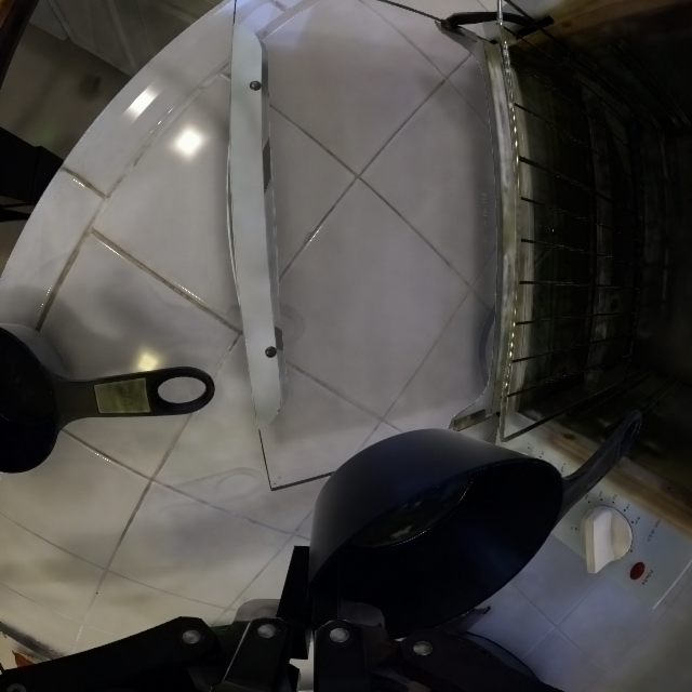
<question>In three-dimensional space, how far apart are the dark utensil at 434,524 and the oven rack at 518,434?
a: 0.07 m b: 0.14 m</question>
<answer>a</answer>
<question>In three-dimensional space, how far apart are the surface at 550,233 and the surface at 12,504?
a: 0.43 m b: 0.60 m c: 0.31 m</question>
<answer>a</answer>
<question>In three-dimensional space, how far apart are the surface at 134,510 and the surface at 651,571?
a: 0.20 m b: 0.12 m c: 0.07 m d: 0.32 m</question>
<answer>d</answer>
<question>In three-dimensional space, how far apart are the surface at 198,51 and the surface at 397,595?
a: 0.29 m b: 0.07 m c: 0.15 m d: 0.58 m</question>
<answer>a</answer>
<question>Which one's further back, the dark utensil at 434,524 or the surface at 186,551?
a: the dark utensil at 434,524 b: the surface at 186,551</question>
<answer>b</answer>
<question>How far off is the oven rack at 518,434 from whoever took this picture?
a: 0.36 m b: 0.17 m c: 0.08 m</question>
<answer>b</answer>
